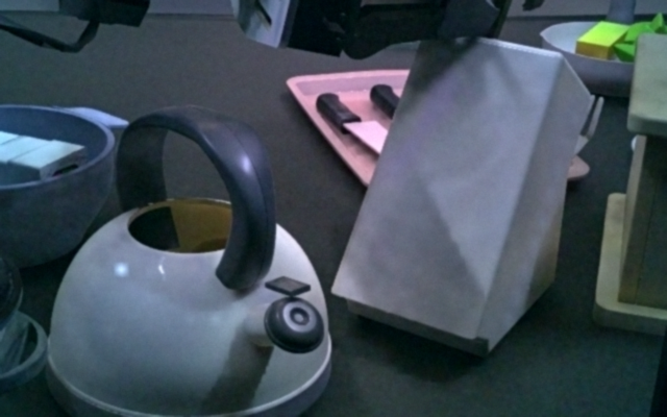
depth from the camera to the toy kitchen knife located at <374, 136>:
76.7 centimetres
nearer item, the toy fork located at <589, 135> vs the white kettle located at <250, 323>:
the white kettle
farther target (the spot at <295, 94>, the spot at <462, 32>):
the spot at <295, 94>
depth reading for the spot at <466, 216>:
52.7 centimetres
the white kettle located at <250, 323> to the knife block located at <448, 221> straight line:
11.7 centimetres
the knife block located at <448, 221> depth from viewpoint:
53.0 centimetres
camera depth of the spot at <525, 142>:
52.4 centimetres
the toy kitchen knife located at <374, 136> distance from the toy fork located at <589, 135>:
20.4 centimetres
